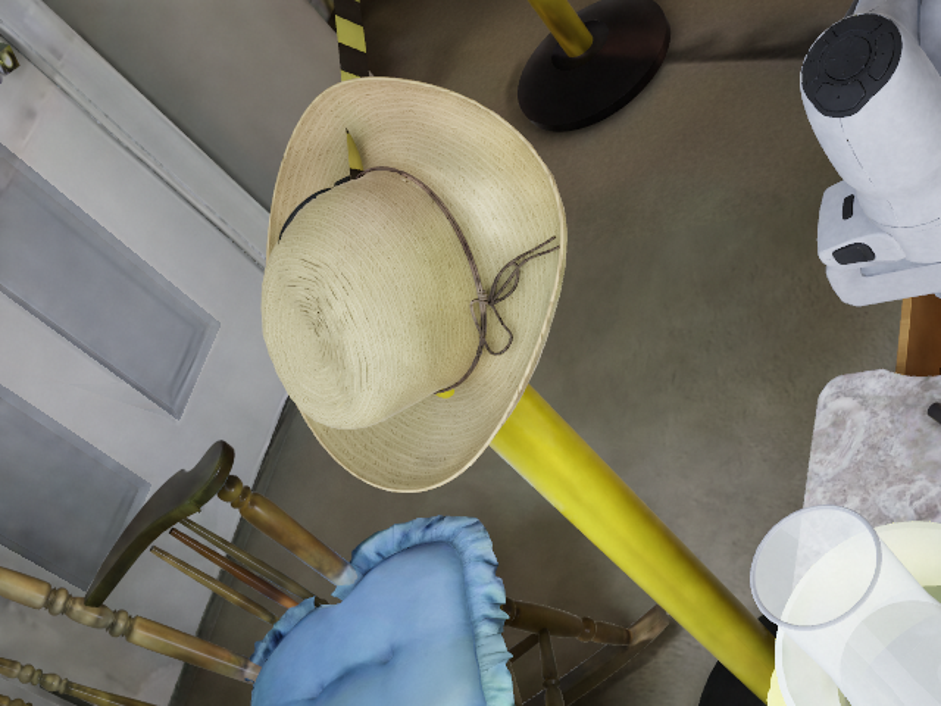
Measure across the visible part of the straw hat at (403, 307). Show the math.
Actual size ≈ 32.0 cm
Endpoints: (368, 483), (447, 90)
Apparent size = sqrt((447 - 368)^2 + (483 - 90)^2) = 401 px
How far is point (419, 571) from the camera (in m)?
1.457
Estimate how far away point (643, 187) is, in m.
2.295
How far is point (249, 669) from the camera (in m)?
1.568
